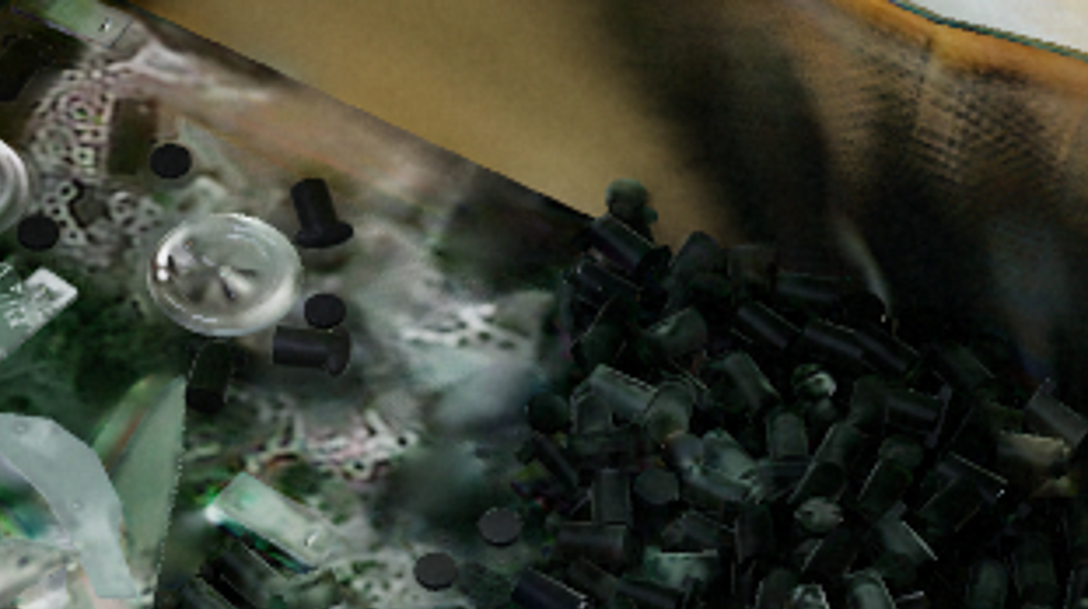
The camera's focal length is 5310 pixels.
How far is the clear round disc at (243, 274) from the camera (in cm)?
119.1
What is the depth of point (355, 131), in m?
1.251
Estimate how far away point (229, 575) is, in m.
1.158
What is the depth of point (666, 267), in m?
1.209
